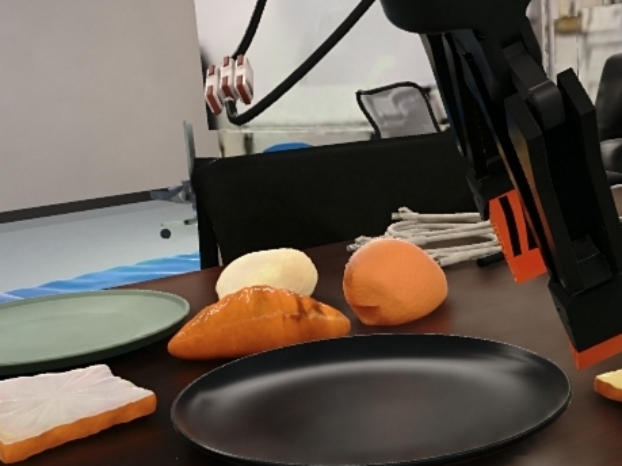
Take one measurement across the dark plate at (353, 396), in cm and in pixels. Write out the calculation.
True size ≈ 25.0 cm
Edges: (171, 418), (572, 391)
Apparent size = √((572 - 171)² + (418 - 391)²) = 402 px
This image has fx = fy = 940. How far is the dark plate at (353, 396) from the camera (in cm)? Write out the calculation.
Distance from the camera = focal length × true size / apparent size = 940 × 25.0 / 402 = 58.5 cm
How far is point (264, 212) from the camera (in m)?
1.32
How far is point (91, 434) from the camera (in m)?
0.62
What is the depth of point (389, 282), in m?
0.81
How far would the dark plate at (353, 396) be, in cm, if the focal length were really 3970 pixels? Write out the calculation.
Distance from the camera = focal length × true size / apparent size = 3970 × 25.0 / 402 = 246.9 cm
